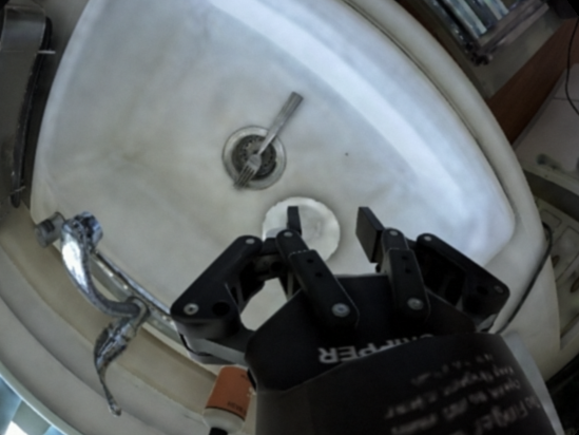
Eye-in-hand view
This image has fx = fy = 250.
Question: Identify whichever of the faucet handle near (112,352) and the soap pump bottle near (229,400) lies farther from the camera.
Answer: The soap pump bottle

Question: How far from the silver fork near (286,114) is the faucet handle near (112,352)?
Answer: Approx. 0.441 metres

Question: How much further from the lens than the faucet spout near (75,241) is the silver fork near (286,114)?
Answer: Approx. 0.280 metres

